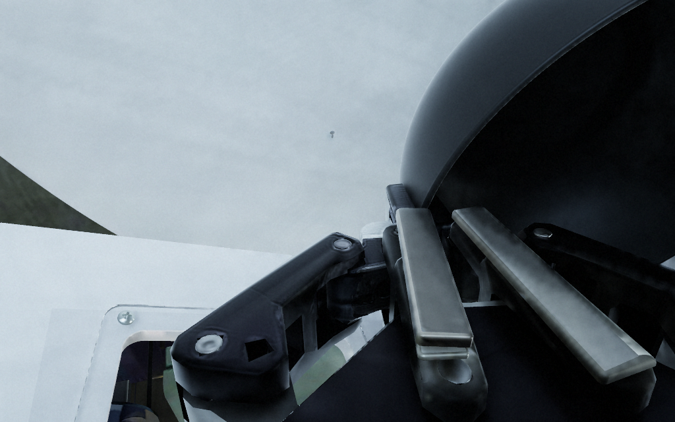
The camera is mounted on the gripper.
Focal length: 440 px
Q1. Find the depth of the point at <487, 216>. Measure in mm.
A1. 111

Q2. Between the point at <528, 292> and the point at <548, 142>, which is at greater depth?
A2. point at <548, 142>

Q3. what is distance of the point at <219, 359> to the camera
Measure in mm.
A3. 82

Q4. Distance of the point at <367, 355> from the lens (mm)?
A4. 86

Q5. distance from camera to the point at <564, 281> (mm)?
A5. 86

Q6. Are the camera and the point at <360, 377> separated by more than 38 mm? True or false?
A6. true

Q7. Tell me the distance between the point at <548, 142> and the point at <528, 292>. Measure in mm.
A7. 172

